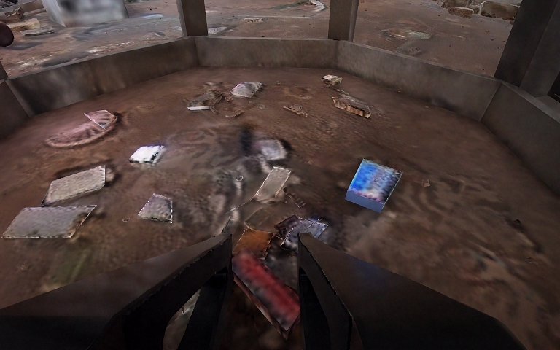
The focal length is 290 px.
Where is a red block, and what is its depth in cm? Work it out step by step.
Position in the image: (278, 301)
Edges: (236, 254), (297, 324)
Size in the image = √((297 − 236)² + (324 − 254)²) = 93 px
Real size ≈ 3.2 cm
Depth = focal length × real size ÷ size in the image = 290 × 3.2 ÷ 93 = 10.0 cm
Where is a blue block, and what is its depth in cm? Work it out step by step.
Position in the image: (378, 185)
Edges: (354, 175), (391, 194)
Size in the image = √((391 − 354)² + (194 − 175)²) = 42 px
Real size ≈ 2.4 cm
Depth = focal length × real size ÷ size in the image = 290 × 2.4 ÷ 42 = 16.6 cm
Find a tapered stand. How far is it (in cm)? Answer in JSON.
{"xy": [496, 103], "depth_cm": 24.2}
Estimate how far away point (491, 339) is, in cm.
3.3
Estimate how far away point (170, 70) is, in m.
0.32
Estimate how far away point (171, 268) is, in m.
0.06
